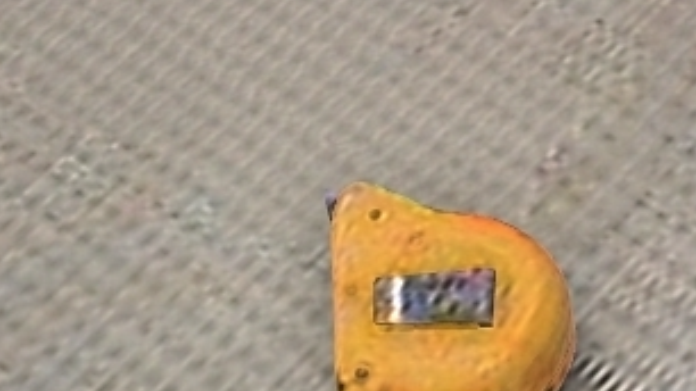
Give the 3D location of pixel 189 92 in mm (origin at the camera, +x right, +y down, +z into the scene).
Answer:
(-51, -33, 853)

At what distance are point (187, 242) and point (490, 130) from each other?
100 mm

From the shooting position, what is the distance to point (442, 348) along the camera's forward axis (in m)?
0.739

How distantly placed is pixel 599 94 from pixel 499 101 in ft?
0.103

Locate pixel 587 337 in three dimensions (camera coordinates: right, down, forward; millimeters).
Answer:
(70, 41, 769)

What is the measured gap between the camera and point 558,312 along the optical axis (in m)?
0.743

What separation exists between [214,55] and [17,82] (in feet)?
0.217

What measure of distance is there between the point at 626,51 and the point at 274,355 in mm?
151

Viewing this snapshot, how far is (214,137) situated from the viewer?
839 millimetres

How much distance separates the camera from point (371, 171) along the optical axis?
2.691 feet

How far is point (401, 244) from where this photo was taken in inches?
30.06

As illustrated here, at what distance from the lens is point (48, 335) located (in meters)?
0.803

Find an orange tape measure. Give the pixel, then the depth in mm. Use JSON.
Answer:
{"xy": [431, 314], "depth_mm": 743}

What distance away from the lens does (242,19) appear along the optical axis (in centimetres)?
86.8

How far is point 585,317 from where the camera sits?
774 mm
